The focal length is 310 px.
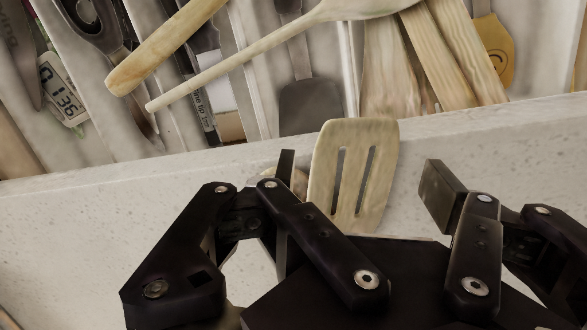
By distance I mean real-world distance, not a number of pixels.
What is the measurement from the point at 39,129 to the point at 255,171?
1.051 feet

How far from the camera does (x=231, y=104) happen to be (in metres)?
0.321

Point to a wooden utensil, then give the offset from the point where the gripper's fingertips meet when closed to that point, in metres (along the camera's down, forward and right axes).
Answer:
(121,74), offset (-0.091, 0.138, -0.204)

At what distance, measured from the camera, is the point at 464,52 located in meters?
0.268

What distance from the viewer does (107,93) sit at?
0.362 m

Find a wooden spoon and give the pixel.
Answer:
(338, 7)

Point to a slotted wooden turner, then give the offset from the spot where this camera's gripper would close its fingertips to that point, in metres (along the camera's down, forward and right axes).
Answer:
[356, 146], offset (-0.011, 0.016, 0.005)

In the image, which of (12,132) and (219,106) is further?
(12,132)

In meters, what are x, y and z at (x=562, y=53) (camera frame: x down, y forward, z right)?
(-0.098, 0.273, 0.236)

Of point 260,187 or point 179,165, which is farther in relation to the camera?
point 179,165

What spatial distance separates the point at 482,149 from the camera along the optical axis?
0.199 metres

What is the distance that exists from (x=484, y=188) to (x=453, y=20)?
145 millimetres

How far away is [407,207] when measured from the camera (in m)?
0.226

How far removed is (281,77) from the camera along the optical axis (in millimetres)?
344

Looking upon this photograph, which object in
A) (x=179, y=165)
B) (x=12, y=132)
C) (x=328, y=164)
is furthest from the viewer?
(x=12, y=132)

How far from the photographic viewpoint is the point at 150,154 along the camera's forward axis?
1.343 feet

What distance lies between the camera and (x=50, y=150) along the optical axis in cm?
38.5

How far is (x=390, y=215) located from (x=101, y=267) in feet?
0.878

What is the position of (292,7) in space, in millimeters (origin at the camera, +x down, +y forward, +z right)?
(-151, 297, -1)

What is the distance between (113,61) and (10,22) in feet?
0.396

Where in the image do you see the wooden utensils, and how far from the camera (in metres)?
[446,12], 0.260 metres
